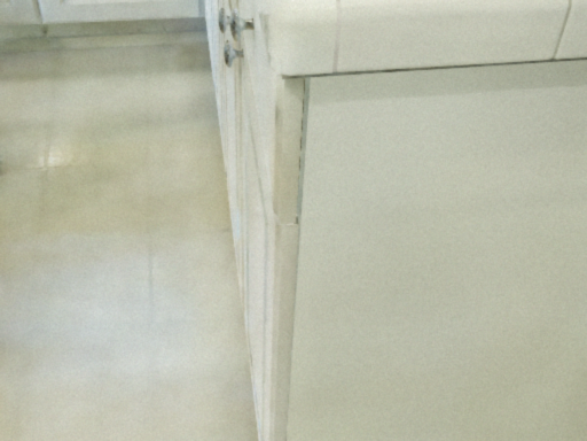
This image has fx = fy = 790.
Operator: Which of these is closer to the viewer: the surface at column 67, row 383 or the surface at column 554, row 381?
Robot: the surface at column 554, row 381
Operator: Which of these is closer to the viewer: the surface at column 30, row 33 or the surface at column 124, row 157?
Robot: the surface at column 124, row 157
Operator: Which of these is closer to the viewer: the surface at column 234, row 87 or the surface at column 546, row 138?
Robot: the surface at column 546, row 138
Operator: I'd like the distance from the camera to the surface at column 44, row 200. (Unit: m)
Robot: Its depth is about 1.68m.
Operator: How far would I have to move to get from the surface at column 30, row 33 to the surface at column 234, row 87 in a straight line? (Unit: m)
Robot: Roughly 1.20m.
